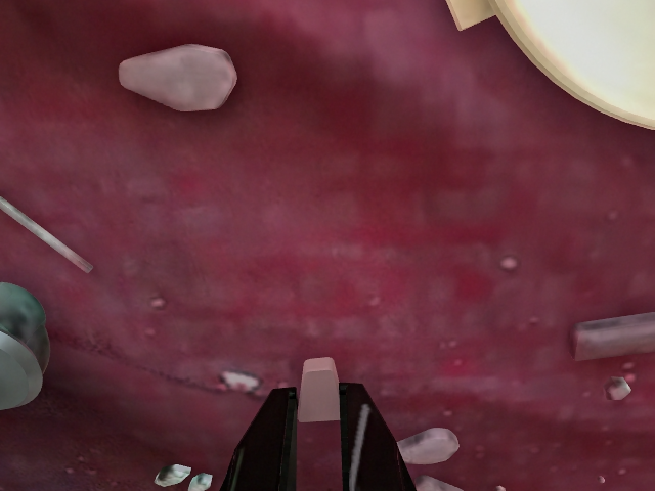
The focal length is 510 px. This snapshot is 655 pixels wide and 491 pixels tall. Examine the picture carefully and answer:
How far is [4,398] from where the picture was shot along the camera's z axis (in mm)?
99

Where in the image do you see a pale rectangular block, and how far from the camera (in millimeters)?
[632, 338], 108 millimeters

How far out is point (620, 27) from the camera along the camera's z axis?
0.080 m

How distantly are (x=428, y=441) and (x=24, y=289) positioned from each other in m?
0.096

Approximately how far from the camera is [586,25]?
0.258 feet

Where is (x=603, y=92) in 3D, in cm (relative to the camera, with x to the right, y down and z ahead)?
(4.3, -2.4, 8.0)

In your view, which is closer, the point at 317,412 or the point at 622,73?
the point at 622,73

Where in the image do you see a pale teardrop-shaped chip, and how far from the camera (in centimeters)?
(164, 74), 8.3 centimeters

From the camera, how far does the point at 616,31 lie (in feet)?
0.262

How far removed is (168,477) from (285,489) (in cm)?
7.1

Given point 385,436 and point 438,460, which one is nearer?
point 385,436

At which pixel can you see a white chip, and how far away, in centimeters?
(178,476), 13.2 centimeters

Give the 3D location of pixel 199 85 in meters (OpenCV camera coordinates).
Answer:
(-0.021, -0.026, 0.084)

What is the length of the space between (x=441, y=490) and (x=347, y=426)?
0.204 feet

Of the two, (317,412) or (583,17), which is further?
(317,412)

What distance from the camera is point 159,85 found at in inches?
3.30

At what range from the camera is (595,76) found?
0.264 ft

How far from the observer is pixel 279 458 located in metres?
0.081

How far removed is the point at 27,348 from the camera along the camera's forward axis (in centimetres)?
9.6

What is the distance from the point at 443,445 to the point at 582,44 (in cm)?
9.2
